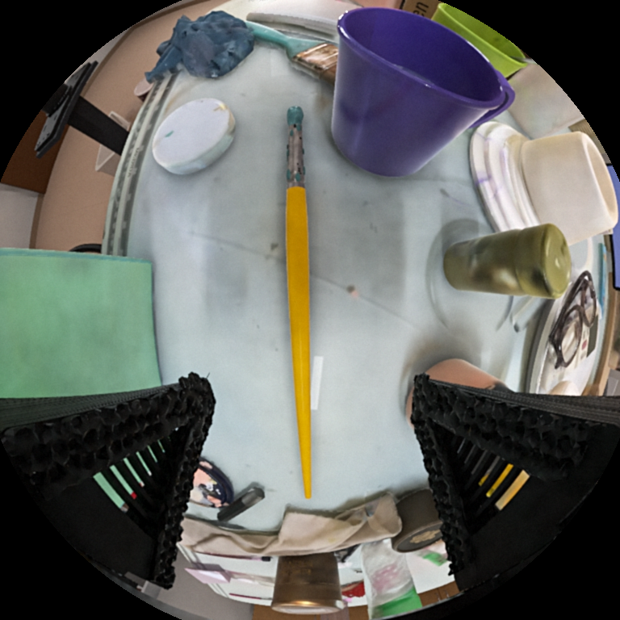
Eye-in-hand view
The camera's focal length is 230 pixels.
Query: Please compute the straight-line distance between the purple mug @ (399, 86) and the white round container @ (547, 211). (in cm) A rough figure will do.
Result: 17 cm
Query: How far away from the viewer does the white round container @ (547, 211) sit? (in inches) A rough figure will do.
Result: 4 in
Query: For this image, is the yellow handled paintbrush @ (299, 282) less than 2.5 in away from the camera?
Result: No
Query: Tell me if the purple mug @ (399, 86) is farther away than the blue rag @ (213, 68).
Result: No
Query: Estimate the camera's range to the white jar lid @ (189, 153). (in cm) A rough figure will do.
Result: 12 cm
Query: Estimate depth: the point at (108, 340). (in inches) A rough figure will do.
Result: 4 in
